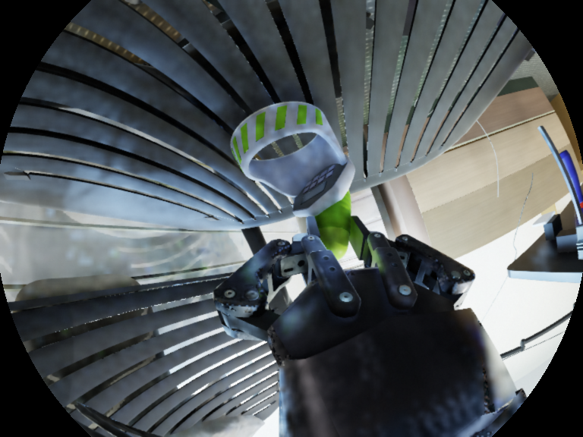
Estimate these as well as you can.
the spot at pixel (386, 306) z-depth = 0.071 meters
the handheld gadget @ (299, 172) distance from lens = 0.204 meters
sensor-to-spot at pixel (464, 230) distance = 0.711 meters
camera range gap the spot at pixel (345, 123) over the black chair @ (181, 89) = 0.063 meters
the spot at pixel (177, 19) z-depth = 0.050 meters
